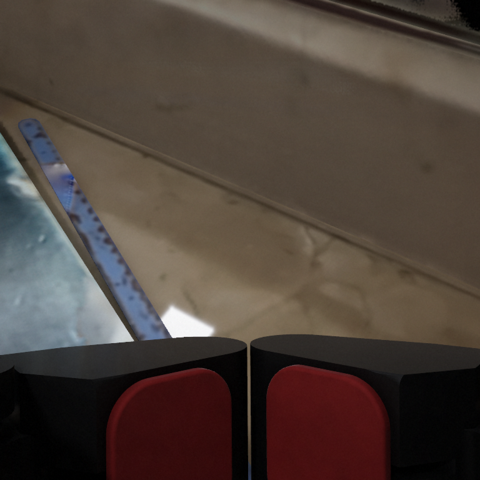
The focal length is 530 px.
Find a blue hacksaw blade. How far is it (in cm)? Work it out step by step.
Position in the image: (102, 243)
Edge pixels: (81, 238), (103, 225)
Apparent size = √((103 - 81)² + (238 - 225)²) = 26 px
Real size ≈ 1.3 cm
Depth = focal length × real size / apparent size = 530 × 1.3 / 26 = 26.5 cm
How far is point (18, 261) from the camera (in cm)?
23.3
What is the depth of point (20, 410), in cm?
10.3
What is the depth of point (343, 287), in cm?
25.7
